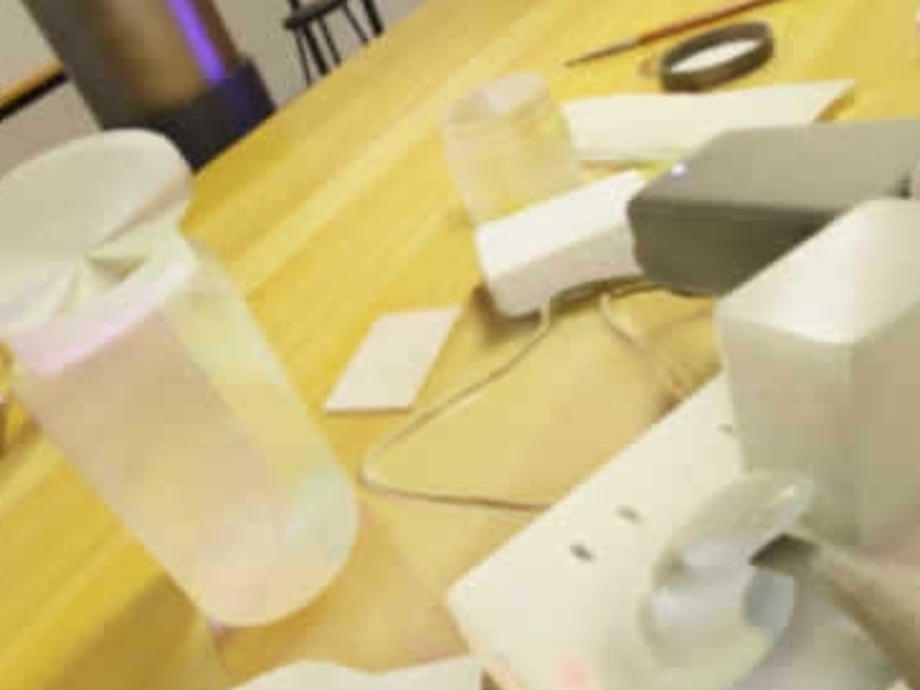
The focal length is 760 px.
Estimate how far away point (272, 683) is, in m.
0.078
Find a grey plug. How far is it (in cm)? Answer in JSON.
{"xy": [728, 605], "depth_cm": 11.4}
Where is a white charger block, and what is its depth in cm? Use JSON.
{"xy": [885, 409], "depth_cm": 11.0}
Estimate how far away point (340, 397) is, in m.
0.281
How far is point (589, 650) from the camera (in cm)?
13.5
